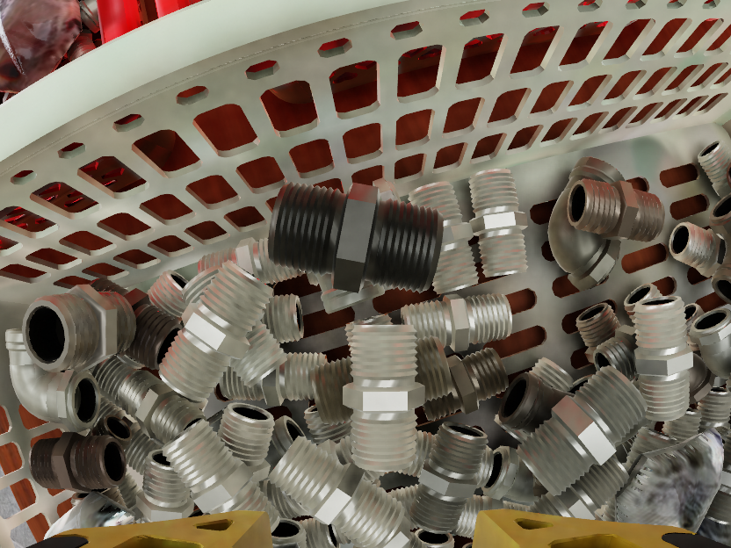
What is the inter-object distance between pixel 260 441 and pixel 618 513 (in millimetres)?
134

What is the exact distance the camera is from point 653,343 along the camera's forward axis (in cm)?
13.3

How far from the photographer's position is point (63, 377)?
0.134m

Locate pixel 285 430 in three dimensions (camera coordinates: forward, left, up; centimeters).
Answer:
(16.8, 3.1, -6.1)

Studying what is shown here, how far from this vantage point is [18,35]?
0.156m

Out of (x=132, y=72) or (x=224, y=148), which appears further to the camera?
(x=224, y=148)

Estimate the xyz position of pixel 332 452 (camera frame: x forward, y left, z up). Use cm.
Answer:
(15.0, 1.1, -6.2)

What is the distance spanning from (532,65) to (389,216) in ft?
0.478

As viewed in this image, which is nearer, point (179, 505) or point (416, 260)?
point (416, 260)

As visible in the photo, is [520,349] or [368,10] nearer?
[368,10]

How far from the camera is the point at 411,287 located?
0.426ft

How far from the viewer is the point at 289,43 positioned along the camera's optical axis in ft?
0.271

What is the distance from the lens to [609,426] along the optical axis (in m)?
0.120

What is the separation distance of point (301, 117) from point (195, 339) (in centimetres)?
12.1

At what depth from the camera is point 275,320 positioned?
0.170 meters

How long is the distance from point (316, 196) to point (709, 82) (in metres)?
0.171

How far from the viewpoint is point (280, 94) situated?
7.33 inches
